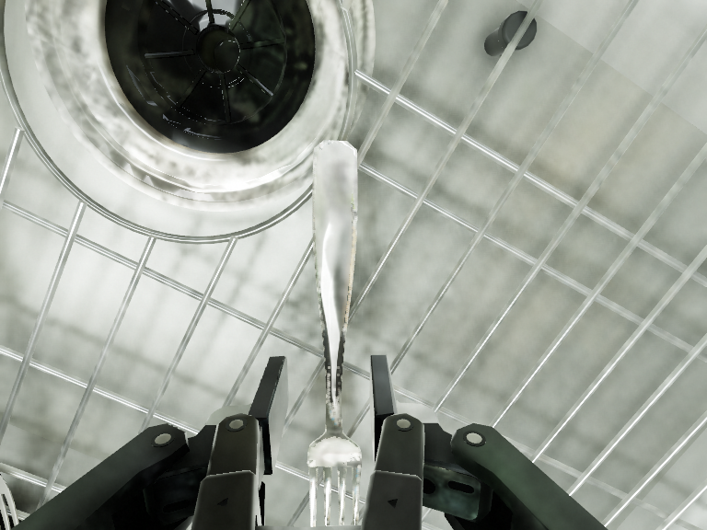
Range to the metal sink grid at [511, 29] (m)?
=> around 0.137 m
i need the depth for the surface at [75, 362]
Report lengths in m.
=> around 0.199 m
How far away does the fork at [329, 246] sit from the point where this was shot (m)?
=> around 0.146 m
